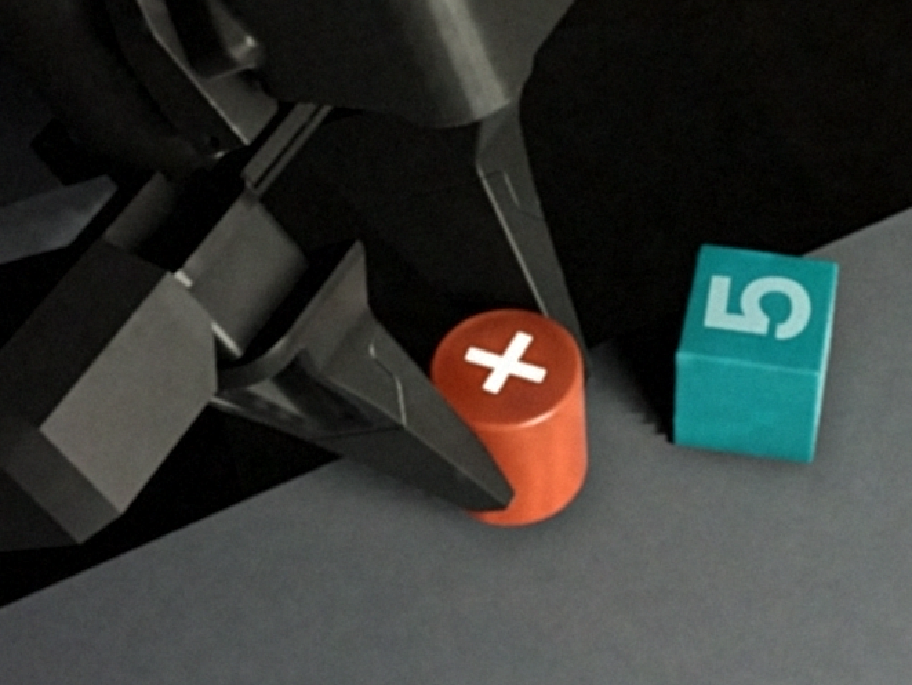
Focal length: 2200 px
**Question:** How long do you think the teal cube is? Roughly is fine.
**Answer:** 4 centimeters.

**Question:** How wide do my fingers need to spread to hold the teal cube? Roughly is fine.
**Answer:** 3 centimeters.

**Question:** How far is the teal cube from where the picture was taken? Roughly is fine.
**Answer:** 44 centimeters.

